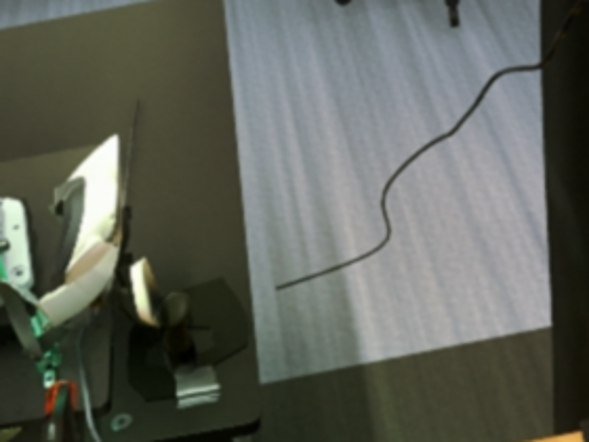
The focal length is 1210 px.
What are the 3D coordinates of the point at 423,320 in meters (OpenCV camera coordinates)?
(0.261, 0.201, 2.434)

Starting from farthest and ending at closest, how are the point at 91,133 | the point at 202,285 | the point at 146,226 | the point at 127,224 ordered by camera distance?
the point at 91,133 > the point at 146,226 > the point at 202,285 > the point at 127,224

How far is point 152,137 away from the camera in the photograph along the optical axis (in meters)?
1.574

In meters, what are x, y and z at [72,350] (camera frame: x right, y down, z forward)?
(-0.232, 0.135, 1.266)

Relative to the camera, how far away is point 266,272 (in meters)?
2.622

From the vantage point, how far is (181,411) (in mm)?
1193

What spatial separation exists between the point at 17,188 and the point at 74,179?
0.353 metres

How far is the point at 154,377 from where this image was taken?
4.028 ft

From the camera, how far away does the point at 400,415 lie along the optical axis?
7.389 feet

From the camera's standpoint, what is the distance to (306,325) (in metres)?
2.477

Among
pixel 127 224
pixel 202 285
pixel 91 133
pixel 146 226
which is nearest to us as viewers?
pixel 127 224

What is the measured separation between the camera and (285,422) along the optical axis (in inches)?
89.93

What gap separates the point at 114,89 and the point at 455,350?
0.983m

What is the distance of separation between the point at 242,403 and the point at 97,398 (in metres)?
0.146

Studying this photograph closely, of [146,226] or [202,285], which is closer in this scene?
[202,285]

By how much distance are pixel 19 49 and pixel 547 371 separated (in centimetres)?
114.3

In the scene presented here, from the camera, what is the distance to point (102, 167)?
113.2 centimetres

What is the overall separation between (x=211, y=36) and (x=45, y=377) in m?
0.687

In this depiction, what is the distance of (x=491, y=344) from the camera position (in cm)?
235.6

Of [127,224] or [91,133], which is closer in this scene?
[127,224]

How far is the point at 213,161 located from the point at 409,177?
4.400ft

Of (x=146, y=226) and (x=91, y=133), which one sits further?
(x=91, y=133)

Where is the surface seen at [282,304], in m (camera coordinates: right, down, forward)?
(-0.024, 0.174, 2.536)
